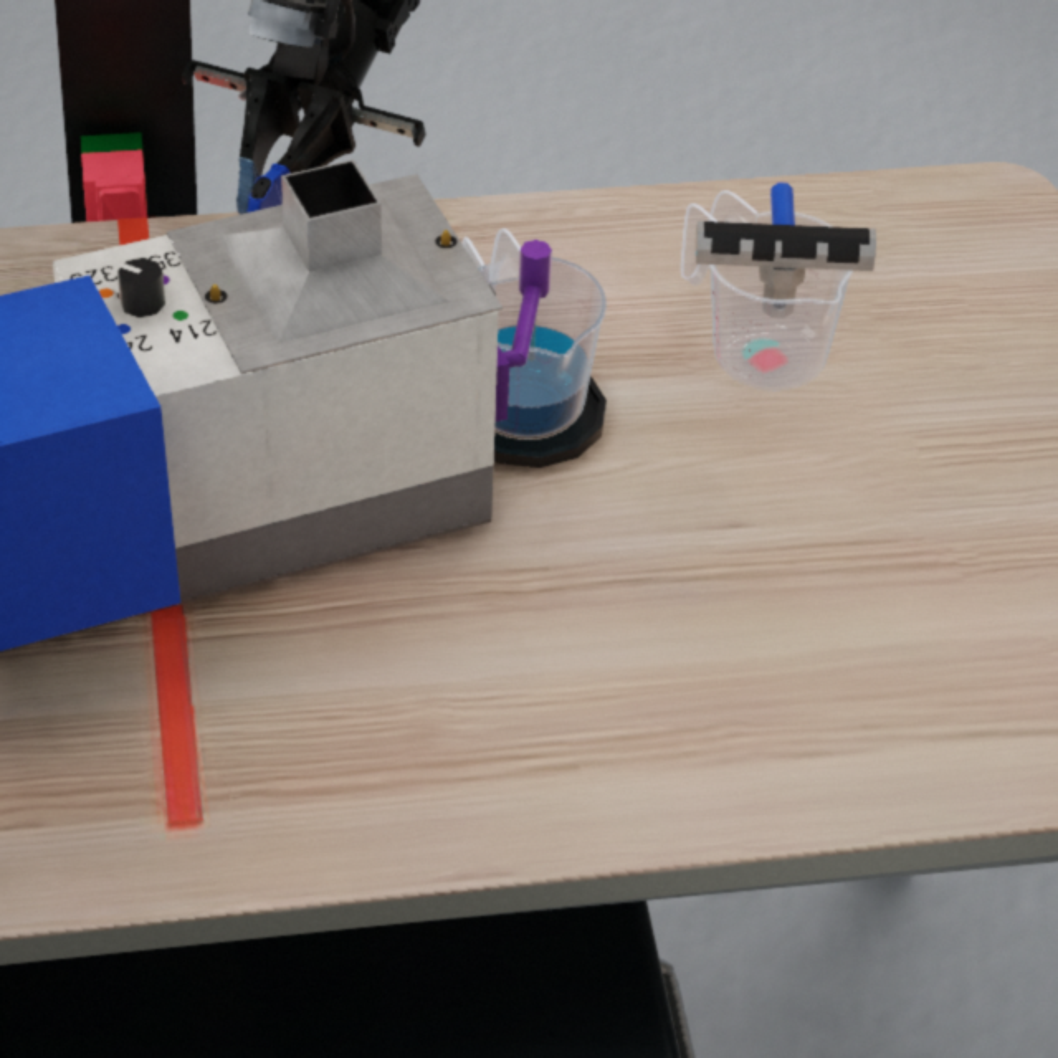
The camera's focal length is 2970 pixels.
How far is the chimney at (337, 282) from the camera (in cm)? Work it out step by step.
Physical span ≈ 10.7 cm
Edges: (309, 170), (353, 346)
Span in the image = sqrt((353 - 309)^2 + (346 - 170)^2) = 181 px
Depth = focal length * physical span / span in the image = 2970 * 10.7 / 181 = 175.6 cm
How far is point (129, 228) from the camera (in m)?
2.020
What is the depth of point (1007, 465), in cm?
187.7
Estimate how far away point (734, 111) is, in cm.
338.1
